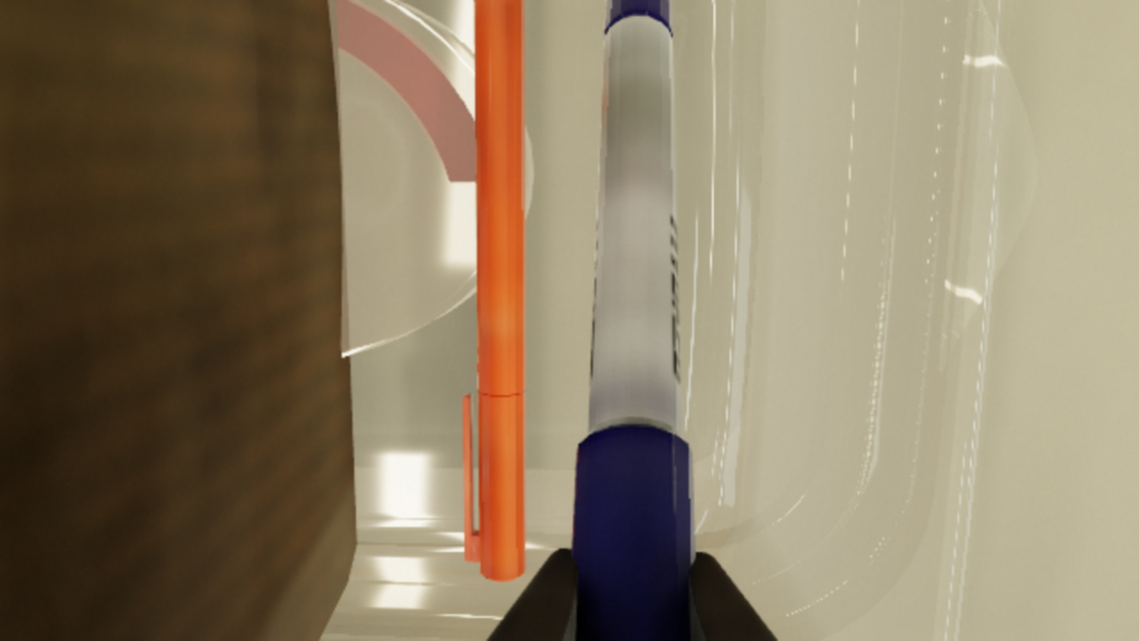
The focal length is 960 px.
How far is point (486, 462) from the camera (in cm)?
19.6
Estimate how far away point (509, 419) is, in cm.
19.3
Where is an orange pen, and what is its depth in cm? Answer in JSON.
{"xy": [508, 50], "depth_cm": 18.0}
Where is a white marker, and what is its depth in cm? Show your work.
Position in the image: (629, 168)
Opposite edges: (596, 219), (675, 219)
Apparent size = 675 - 596 = 79 px
True size ~ 1.1 cm
Depth = focal length * true size / apparent size = 960 * 1.1 / 79 = 13.4 cm
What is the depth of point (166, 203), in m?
0.12
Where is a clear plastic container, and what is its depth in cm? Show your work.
Position in the image: (385, 271)
Opposite edges: (342, 177), (475, 172)
Apparent size = sqrt((475 - 342)**2 + (177 - 172)**2) = 133 px
True size ~ 2.8 cm
Depth = focal length * true size / apparent size = 960 * 2.8 / 133 = 20.2 cm
